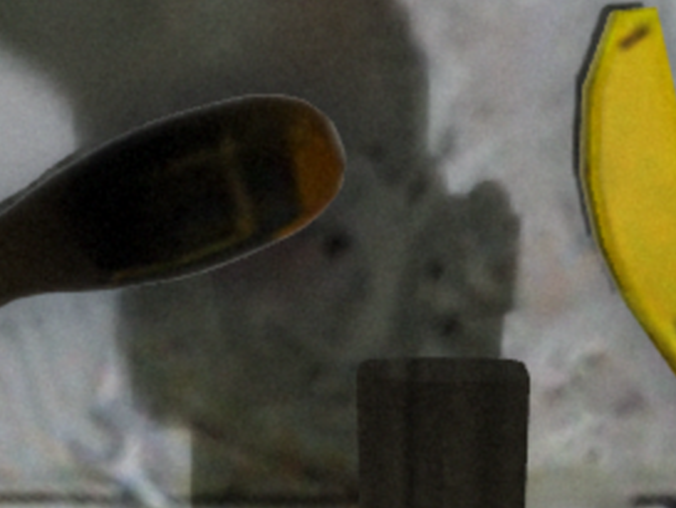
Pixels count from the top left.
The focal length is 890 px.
[request] Where along the depth axis is the dark grey block located at (469,504), counting from the camera?
[reply] 162 mm.
[request] Report the depth value at the point at (654,221).
[reply] 203 mm.
[request] the depth at the point at (35,256)?
[reply] 204 mm.
[request] Given the point at (409,496) and the point at (657,157), return the one farther from the camera.
[reply] The point at (657,157).
